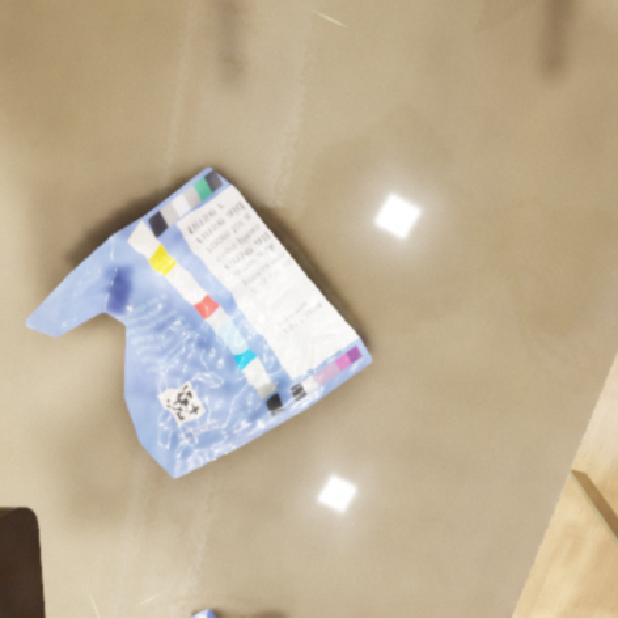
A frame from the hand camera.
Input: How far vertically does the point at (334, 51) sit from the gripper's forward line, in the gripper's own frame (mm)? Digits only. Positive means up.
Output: 95
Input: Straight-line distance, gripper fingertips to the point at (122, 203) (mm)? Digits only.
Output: 126
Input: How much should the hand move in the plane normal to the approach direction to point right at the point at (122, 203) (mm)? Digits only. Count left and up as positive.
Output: (75, 54)
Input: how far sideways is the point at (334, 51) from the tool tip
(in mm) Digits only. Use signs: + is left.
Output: 12
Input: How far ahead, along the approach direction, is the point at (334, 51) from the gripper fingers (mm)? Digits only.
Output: 81
